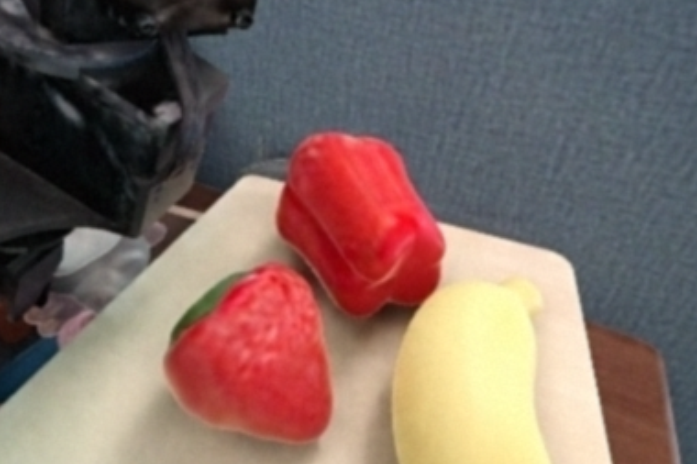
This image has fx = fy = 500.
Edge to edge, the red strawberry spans 3.7 centimetres.
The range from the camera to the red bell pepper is 14.5 centimetres.
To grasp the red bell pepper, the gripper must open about 4.4 centimetres.
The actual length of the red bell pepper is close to 6.2 centimetres.
